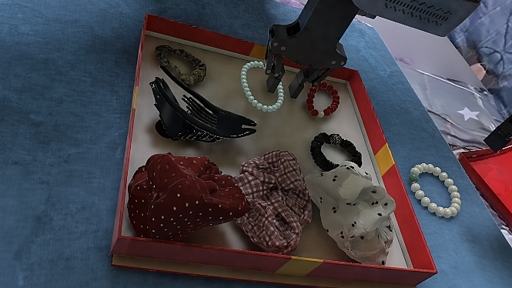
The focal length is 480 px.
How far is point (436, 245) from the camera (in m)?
0.479
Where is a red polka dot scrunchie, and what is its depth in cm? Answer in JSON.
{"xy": [202, 196], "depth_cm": 32.6}
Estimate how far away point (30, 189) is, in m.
0.357
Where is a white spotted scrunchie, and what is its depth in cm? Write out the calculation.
Location: (357, 232)
Edge pixels: (323, 171), (388, 248)
Apparent span = sqrt((388 - 323)^2 + (248 - 171)^2) = 101 px
Real span: about 8.7 cm
Depth = focal length * real span / apparent span = 480 * 8.7 / 101 = 41.3 cm
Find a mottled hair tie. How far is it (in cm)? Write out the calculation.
Location: (197, 75)
Edge pixels: (155, 48), (203, 79)
Apparent span = sqrt((203 - 155)^2 + (79 - 48)^2) = 57 px
Real span: about 6.2 cm
Depth = focal length * real span / apparent span = 480 * 6.2 / 57 = 52.2 cm
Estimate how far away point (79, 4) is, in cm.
52.9
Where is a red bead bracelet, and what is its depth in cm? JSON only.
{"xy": [329, 109], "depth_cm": 54.1}
